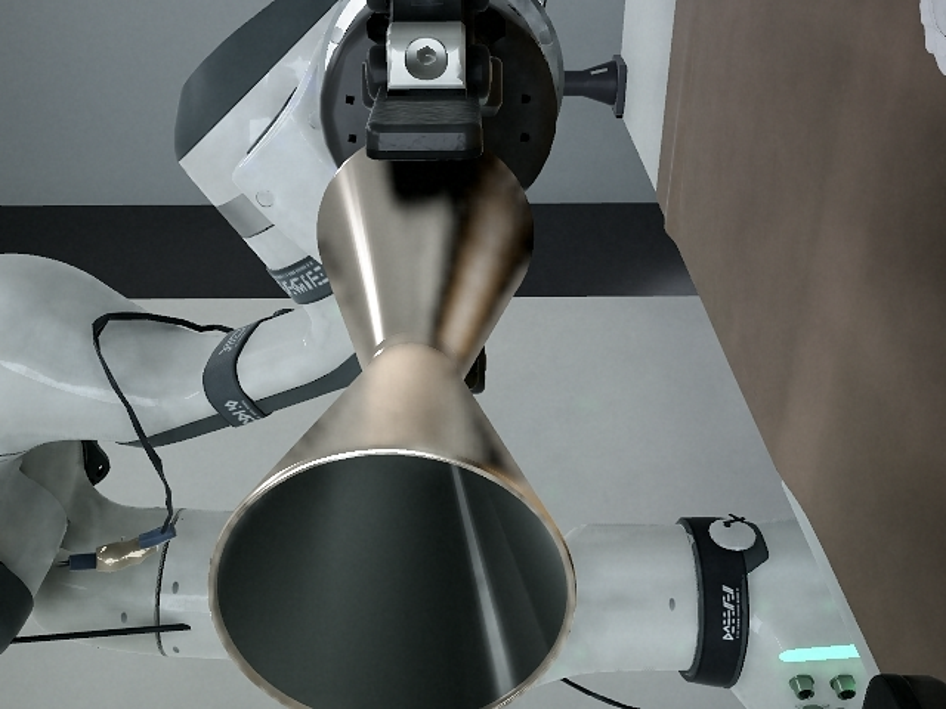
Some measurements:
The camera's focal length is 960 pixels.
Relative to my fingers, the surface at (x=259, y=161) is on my left.
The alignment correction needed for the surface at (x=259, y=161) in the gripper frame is 7.5 cm left and 2.0 cm down.
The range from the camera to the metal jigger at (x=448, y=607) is 12.3 cm.
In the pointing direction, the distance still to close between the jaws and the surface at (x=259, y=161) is 27.5 cm.
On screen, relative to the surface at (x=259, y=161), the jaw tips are lower.
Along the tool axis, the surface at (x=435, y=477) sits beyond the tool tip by 3.7 cm.
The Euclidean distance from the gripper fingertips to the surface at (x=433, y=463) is 4.0 cm.
